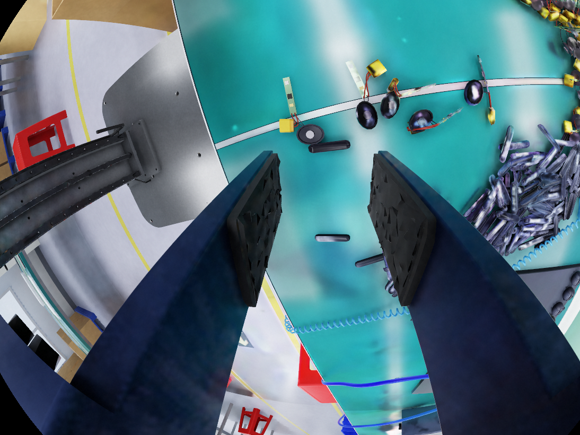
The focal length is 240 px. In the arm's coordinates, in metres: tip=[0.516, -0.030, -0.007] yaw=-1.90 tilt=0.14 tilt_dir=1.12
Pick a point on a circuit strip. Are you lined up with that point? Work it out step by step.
Circuit strip: at (564, 128)
Spot straight below the gripper: (337, 146)
Error right in the image ≈ 0.191 m
Error up in the image ≈ 0.040 m
Image right, in the arm's axes = (cos(yaw), sin(yaw)) = (cos(-1.90), sin(-1.90)) = (-0.323, -0.946)
Image up, in the arm's axes = (-sin(yaw), cos(yaw)) = (0.946, -0.323)
Move = error right × image right + error up × image up = 0.191 × (-0.323, -0.946) + 0.040 × (0.946, -0.323) = (-0.024, -0.194) m
Target = tip + move = (0.516, -0.030) + (-0.024, -0.194) = (0.492, -0.224) m
Distance to move = √((-0.024)² + (-0.194)²) = 0.195 m
Lined up (within 0.02 m)? 0.195 ≥ 0.02, so no
